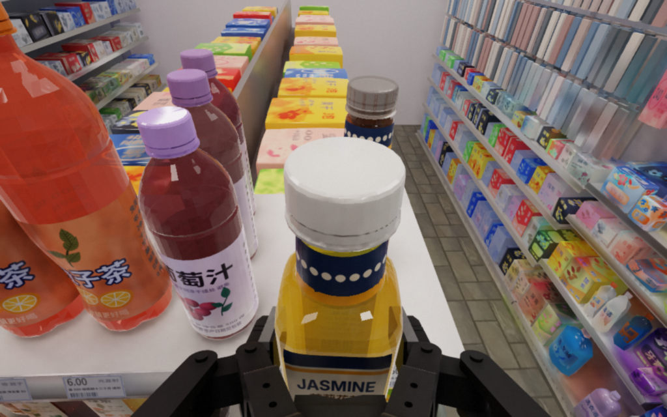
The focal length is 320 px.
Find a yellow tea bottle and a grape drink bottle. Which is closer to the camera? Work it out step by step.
Yellow tea bottle: at (322, 290), depth: about 12.4 cm
Grape drink bottle: at (206, 273), depth: about 23.8 cm
Comparison: 12.4 < 23.8
Answer: yellow tea bottle
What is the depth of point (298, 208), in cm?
10.2
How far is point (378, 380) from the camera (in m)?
0.14
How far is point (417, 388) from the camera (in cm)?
10.5
